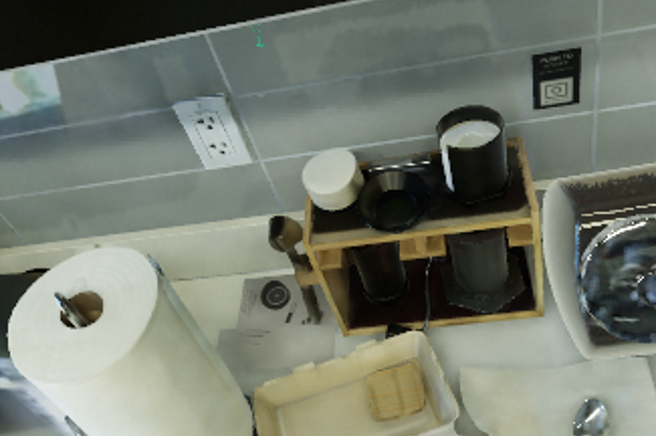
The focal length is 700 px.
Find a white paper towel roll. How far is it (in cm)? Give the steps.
Location: (178, 418)
Endpoints: (84, 431), (195, 321)
Apparent size = √((195 - 84)² + (431 - 321)²) = 156 px
True size ≈ 14.3 cm
Distance from the camera = focal length · true size / apparent size = 700 · 14.3 / 156 = 64.2 cm
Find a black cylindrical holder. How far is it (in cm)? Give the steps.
Location: (471, 174)
Endpoints: (448, 158), (506, 154)
Apparent size = √((506 - 448)² + (158 - 154)²) = 58 px
True size ≈ 6.0 cm
Distance from the camera = focal length · true size / apparent size = 700 · 6.0 / 58 = 72.4 cm
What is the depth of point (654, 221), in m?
0.670
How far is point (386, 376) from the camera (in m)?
0.849
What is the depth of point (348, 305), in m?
0.933
